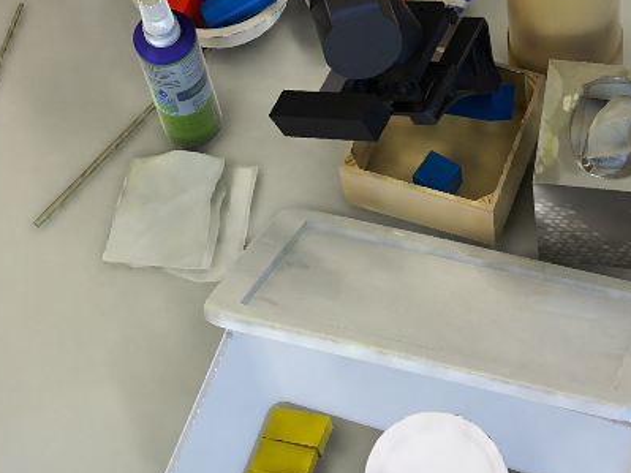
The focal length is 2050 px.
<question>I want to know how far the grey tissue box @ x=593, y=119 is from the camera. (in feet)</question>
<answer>5.2</answer>
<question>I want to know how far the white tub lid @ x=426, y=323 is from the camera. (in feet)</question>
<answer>5.0</answer>
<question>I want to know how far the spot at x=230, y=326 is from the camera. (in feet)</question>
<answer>4.9</answer>
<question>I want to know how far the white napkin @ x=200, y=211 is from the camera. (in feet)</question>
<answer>5.5</answer>
